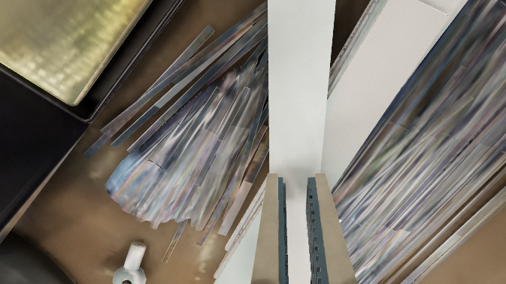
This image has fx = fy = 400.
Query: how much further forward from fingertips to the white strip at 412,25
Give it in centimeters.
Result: Roughly 1.0 centimeters
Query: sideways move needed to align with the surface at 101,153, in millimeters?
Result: 86 millimeters left
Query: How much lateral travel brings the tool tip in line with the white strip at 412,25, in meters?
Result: 0.037 meters right
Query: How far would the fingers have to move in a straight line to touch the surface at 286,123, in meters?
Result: Roughly 0.032 meters
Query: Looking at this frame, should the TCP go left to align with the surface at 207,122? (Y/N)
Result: Y
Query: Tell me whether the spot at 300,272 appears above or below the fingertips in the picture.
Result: Below
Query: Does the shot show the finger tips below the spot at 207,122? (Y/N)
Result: Y
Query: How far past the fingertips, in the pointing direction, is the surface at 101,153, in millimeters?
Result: Roughly 22 millimeters
